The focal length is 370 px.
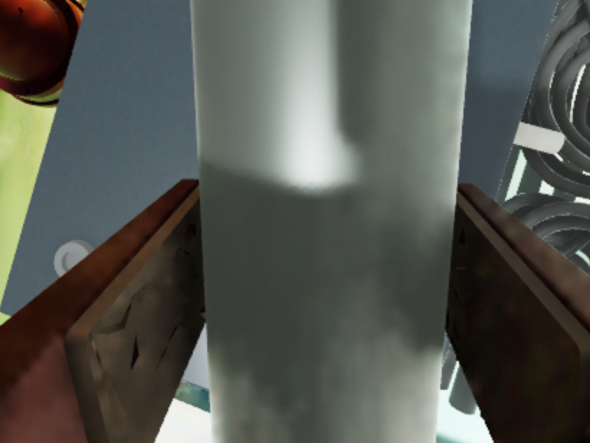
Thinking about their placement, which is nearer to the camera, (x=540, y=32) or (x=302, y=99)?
(x=302, y=99)

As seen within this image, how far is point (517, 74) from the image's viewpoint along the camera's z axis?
0.160 m

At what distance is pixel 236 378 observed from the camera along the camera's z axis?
0.052 m

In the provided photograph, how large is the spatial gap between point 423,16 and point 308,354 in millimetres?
41

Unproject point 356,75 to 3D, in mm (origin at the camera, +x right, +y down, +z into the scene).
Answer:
(7, -16, 39)

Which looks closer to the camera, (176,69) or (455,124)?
(455,124)

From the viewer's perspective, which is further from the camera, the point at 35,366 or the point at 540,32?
the point at 540,32

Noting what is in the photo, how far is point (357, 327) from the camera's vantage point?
46mm

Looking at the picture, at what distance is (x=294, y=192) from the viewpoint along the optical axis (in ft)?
0.139

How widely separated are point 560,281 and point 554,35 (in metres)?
0.198

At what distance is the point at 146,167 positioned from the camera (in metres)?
0.190

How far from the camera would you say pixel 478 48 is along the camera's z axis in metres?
0.162

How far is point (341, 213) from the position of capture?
4.2cm

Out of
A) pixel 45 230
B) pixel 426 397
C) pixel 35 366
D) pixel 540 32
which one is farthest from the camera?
pixel 45 230

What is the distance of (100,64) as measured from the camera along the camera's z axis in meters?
0.192

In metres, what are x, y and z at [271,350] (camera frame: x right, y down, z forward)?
(-0.003, 0.016, 0.048)

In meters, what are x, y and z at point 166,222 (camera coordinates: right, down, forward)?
(-0.018, 0.000, 0.054)

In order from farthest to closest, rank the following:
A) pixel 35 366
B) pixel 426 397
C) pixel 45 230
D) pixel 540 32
pixel 45 230
pixel 540 32
pixel 426 397
pixel 35 366

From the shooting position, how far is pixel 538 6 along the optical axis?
0.157 meters

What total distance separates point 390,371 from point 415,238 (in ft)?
0.057

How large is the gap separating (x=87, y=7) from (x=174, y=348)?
0.208 meters

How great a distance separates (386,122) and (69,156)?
0.661 ft
